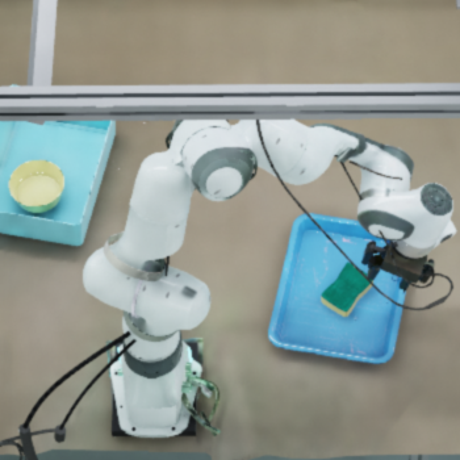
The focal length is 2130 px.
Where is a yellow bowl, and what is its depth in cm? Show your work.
Location: (28, 182)
Opposite edges: (9, 186), (62, 186)
Span in the image = 62 - 9 = 53 px
Physical span ≈ 11.4 cm
Distance = focal length · physical span / span in the image = 2130 · 11.4 / 53 = 458.2 cm
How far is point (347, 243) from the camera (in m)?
4.559
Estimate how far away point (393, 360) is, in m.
4.417
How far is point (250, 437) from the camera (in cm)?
432.4
